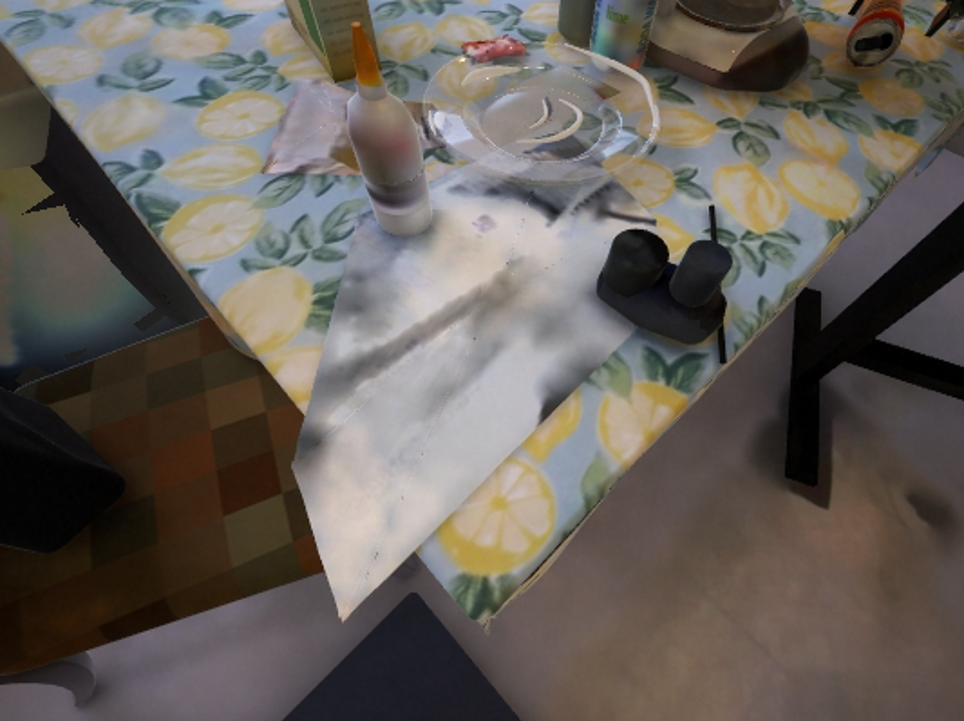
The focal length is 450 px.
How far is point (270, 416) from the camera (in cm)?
61.7
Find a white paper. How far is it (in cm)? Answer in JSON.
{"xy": [377, 429], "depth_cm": 29.0}
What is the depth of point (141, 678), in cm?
81.5
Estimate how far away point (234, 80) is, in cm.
46.6
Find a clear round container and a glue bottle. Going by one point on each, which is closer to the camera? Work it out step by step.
Clear round container: at (512, 129), depth ≈ 45.4 cm
Glue bottle: at (386, 177), depth ≈ 32.2 cm
Comparison: 32.2 < 45.4
Closer: glue bottle
